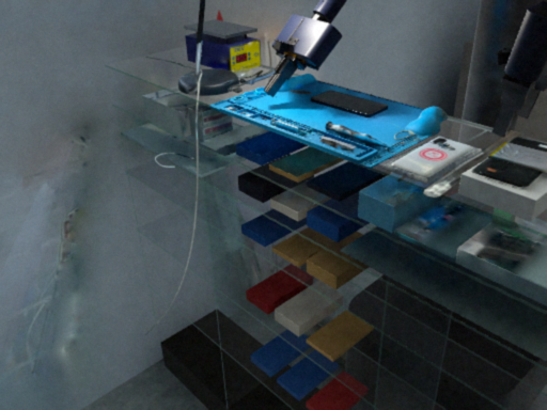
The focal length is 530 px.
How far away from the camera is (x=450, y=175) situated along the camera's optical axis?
85.8 centimetres

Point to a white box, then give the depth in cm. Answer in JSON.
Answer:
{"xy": [510, 201], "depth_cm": 74.7}

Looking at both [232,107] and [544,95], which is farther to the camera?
[544,95]

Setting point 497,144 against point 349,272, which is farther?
point 349,272

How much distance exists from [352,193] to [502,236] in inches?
11.81

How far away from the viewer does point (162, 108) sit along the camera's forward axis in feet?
4.46

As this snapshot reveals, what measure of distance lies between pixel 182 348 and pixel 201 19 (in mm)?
1297

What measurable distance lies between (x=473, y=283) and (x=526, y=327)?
123 mm

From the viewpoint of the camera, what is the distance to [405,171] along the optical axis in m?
0.86

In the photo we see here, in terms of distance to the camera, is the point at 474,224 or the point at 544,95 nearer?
the point at 474,224

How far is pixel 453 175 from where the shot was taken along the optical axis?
0.86m

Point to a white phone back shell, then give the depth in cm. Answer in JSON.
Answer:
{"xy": [435, 161], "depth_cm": 87.9}

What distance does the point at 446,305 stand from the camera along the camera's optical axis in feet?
2.97

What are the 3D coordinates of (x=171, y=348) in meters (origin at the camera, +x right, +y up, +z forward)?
(-0.396, -0.558, 2.042)

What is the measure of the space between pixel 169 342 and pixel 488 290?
144.0cm

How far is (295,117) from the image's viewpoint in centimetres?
109.8

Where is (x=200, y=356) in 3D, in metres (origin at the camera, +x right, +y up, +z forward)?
(-0.279, -0.576, 2.005)

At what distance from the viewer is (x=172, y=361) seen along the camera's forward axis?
80.66 inches

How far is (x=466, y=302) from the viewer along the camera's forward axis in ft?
2.98
